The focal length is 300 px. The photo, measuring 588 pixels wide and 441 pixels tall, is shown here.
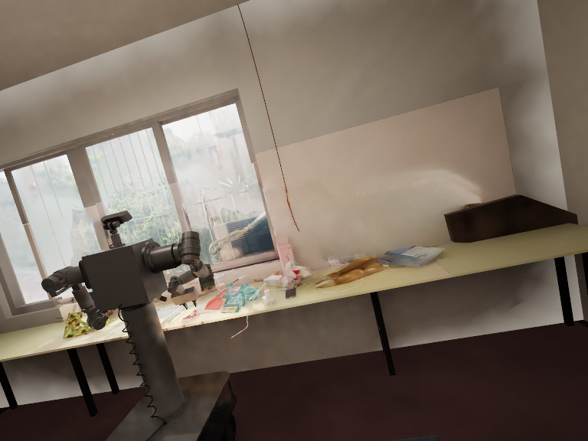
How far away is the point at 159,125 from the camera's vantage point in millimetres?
2475

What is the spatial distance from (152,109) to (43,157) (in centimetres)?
118.8

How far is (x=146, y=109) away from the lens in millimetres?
2386

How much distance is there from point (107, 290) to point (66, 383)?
2226 mm

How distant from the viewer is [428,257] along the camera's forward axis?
1926 millimetres

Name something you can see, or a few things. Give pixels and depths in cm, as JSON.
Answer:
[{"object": "brown bag", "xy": [352, 269], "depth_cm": 207.0}, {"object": "white plastic bag", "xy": [295, 272], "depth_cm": 212.8}, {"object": "flat package", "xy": [416, 254], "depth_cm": 199.2}]

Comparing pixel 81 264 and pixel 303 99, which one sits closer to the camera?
pixel 81 264

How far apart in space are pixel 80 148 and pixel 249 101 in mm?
1554

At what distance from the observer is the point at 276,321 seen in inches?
98.53

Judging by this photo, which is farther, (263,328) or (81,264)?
(263,328)

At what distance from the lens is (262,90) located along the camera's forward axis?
7.363 feet

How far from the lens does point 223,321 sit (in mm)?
2565

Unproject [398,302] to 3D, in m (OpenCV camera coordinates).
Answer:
(0.811, 0.633, 2.344)

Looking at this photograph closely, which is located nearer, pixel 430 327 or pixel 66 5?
pixel 66 5

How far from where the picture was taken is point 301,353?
8.250 ft

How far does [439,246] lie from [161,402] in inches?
79.27

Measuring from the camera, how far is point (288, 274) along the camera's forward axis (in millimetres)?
2149

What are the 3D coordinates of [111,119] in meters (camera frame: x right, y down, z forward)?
(-1.473, -0.818, 2.436)
